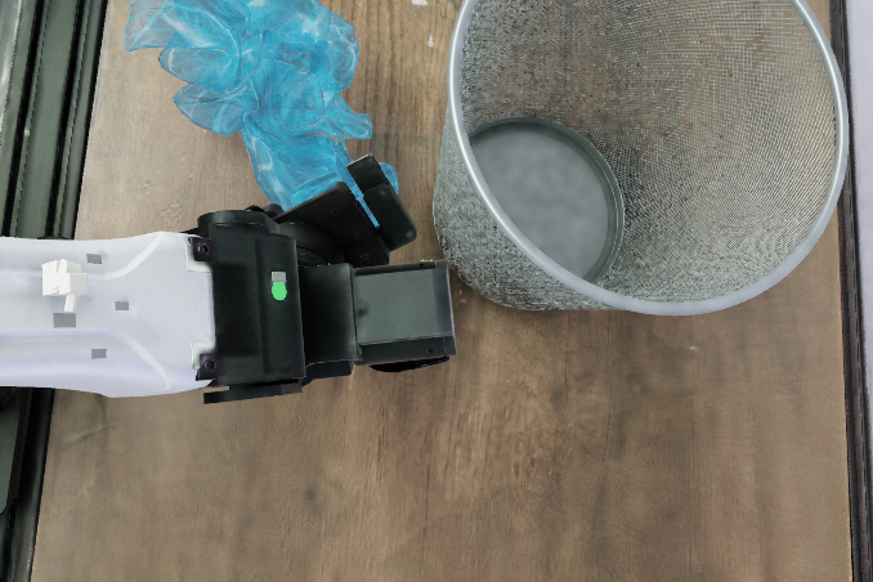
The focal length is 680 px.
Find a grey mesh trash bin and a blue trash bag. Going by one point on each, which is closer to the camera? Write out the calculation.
Grey mesh trash bin: at (516, 177), depth ≈ 62.8 cm
Blue trash bag: at (269, 66), depth ≈ 51.9 cm
Compare the depths: 51.9 < 62.8
Closer to the camera: blue trash bag
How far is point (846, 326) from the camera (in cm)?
70.1
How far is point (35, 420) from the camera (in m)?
0.513
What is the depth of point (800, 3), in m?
0.402
